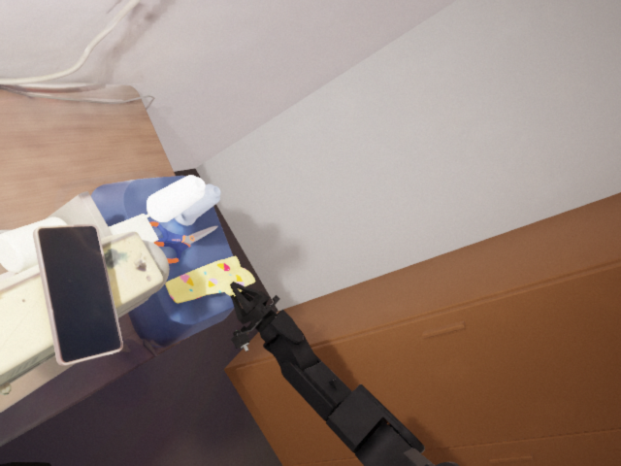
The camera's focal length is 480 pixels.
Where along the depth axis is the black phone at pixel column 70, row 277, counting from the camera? 586 mm
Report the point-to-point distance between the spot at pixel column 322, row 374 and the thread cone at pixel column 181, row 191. 508 mm
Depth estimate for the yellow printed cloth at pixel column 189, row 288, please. 998 mm
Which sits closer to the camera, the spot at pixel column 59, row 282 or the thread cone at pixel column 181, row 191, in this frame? The spot at pixel column 59, row 282
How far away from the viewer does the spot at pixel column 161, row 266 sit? 738 mm
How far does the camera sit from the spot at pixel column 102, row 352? 585 mm
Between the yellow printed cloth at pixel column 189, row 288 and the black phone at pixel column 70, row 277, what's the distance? 419 mm
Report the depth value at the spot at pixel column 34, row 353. 542 mm
